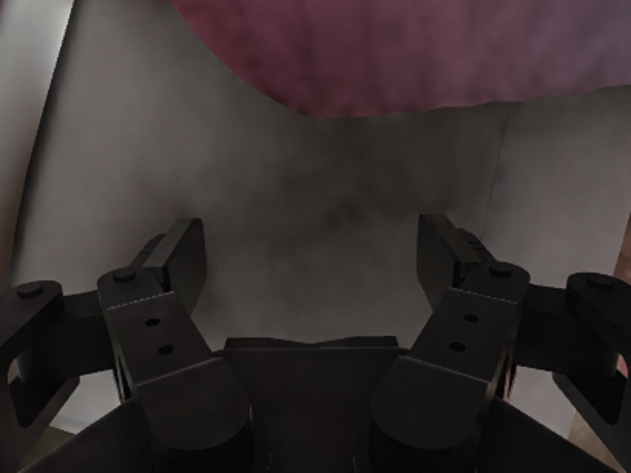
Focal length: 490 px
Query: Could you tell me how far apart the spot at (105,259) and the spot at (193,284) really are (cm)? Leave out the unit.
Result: 7.3
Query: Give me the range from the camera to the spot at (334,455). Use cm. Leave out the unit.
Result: 6.5
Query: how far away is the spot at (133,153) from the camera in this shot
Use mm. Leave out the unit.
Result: 192
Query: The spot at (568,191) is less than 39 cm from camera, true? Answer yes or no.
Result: yes
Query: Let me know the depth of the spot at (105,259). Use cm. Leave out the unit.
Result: 19.4
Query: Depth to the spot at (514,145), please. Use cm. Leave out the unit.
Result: 19.9
